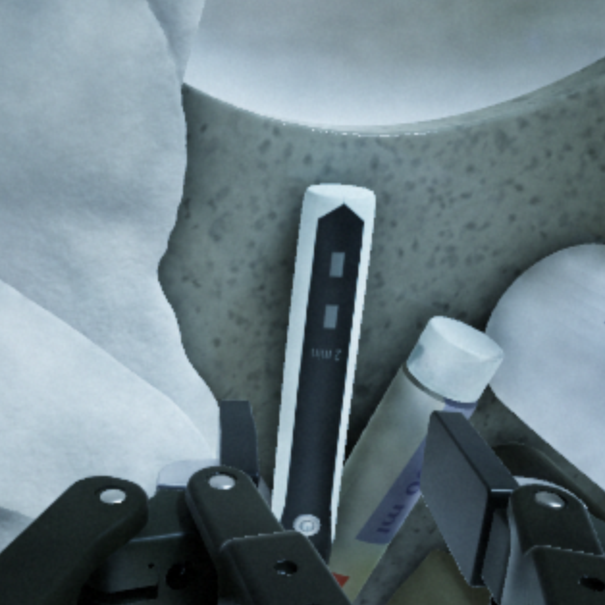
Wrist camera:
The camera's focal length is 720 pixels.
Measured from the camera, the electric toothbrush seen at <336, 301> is 244 mm away.
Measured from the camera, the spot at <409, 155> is 261 mm away.
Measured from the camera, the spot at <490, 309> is 295 mm away.
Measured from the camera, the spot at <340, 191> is 241 mm away.
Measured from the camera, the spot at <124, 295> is 237 mm away.
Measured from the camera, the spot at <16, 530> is 252 mm away.
